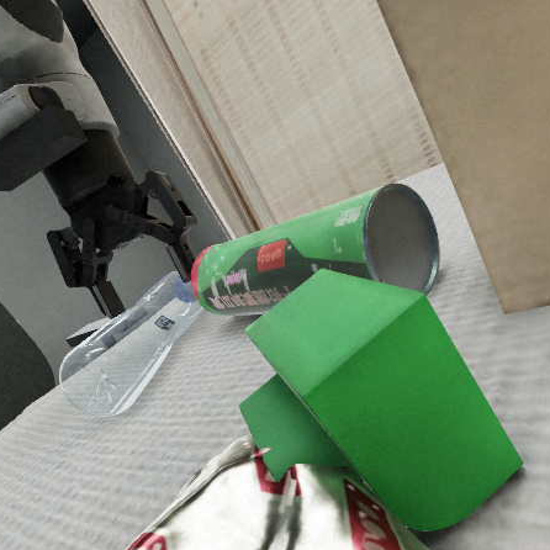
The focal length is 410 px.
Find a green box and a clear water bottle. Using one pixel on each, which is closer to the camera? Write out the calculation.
Green box: pixel (407, 438), depth ≈ 10.0 cm
Clear water bottle: pixel (125, 371), depth ≈ 28.7 cm
Depths: 10.0 < 28.7
Answer: green box
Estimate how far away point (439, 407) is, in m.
0.101
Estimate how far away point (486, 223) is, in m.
0.169
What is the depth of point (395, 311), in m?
0.096
